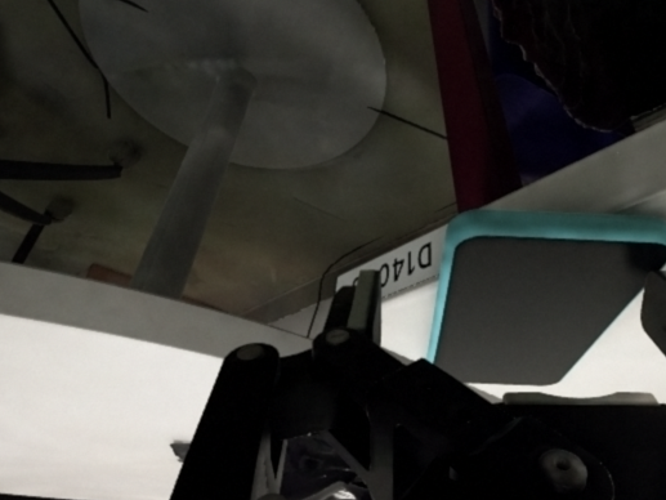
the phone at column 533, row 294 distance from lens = 0.159 meters
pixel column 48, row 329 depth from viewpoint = 0.256 meters
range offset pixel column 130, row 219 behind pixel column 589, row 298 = 1.416 meters
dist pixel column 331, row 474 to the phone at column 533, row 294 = 0.312 meters
